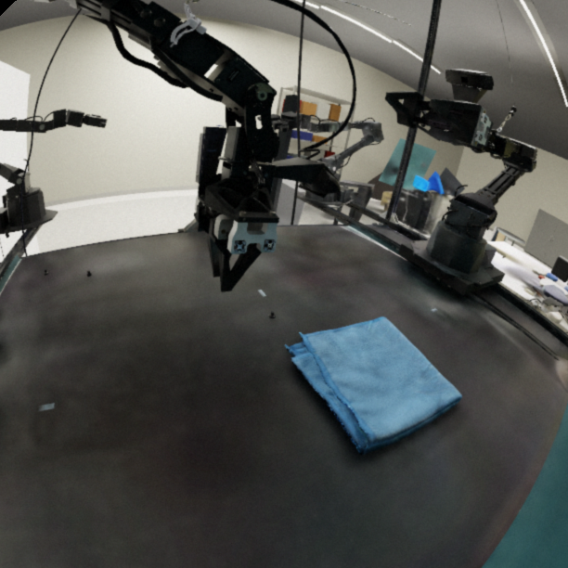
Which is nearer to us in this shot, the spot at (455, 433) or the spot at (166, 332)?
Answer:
the spot at (455, 433)
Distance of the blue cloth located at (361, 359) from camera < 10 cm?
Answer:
no
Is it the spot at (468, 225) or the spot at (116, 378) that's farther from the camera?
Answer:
the spot at (468, 225)
